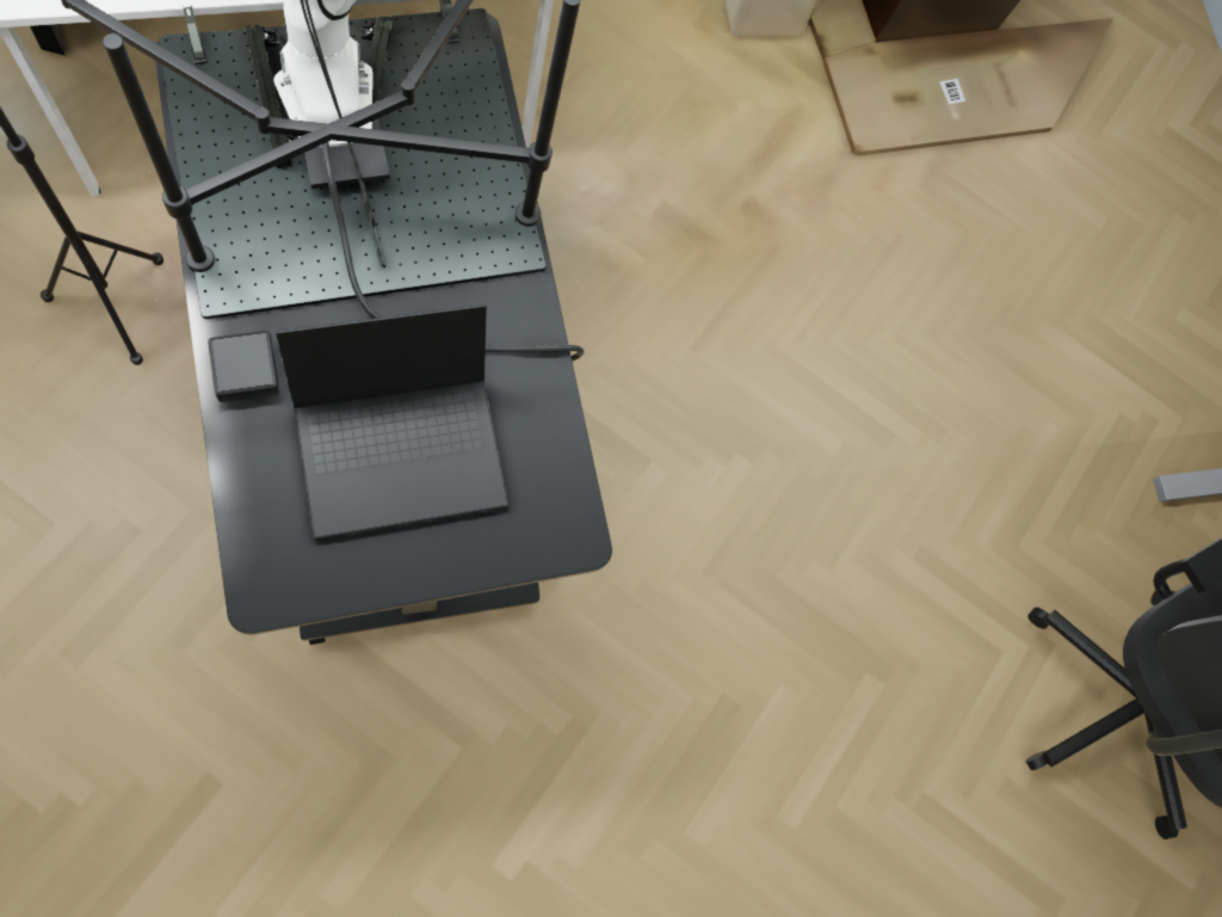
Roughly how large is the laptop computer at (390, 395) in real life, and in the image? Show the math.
Actual size ≈ 38.0 cm
Endpoints: (380, 317), (408, 525)
Apparent size = √((408 − 380)² + (525 − 317)²) = 210 px
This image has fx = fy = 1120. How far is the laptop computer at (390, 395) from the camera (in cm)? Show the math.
Distance = focal length × actual size / apparent size = 1120 × 38.0 / 210 = 202.7 cm
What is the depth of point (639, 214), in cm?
314.0
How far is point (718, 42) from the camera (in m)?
3.358
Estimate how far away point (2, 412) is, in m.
2.700
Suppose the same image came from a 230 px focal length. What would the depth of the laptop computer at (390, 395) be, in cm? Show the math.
Distance = focal length × actual size / apparent size = 230 × 38.0 / 210 = 41.6 cm
